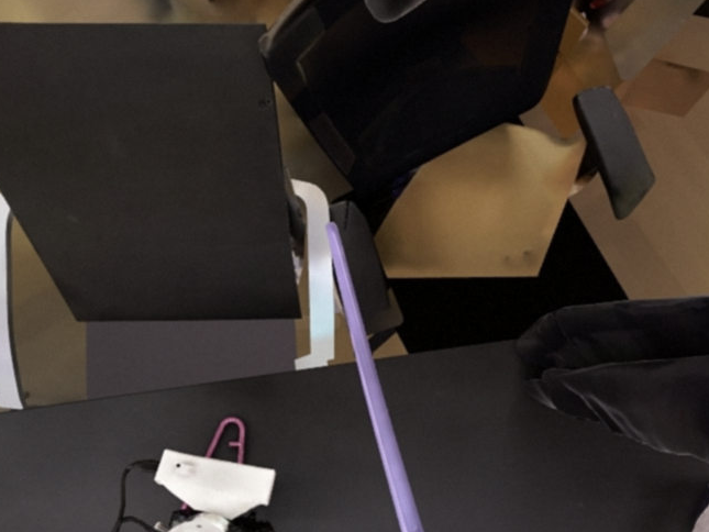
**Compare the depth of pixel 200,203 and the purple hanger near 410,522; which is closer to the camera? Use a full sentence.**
Between the purple hanger near 410,522 and pixel 200,203, the nearer to the camera turns out to be the purple hanger near 410,522.

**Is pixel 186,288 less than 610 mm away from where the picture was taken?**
nope

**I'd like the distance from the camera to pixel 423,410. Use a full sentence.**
In this image, the depth of pixel 423,410 is roughly 900 mm.

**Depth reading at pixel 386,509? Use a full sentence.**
The estimated depth of pixel 386,509 from the camera is 876 mm.

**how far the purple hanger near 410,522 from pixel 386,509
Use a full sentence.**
The distance of the purple hanger near 410,522 from pixel 386,509 is about 667 mm.

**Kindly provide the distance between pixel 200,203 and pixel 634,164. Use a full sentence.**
Measured in 3D, the distance from pixel 200,203 to pixel 634,164 is 781 mm.

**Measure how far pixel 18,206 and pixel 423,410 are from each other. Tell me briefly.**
The straight-line distance between pixel 18,206 and pixel 423,410 is 727 mm.

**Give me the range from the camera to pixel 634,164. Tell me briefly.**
Along the camera's viewing axis, pixel 634,164 is 1073 mm out.

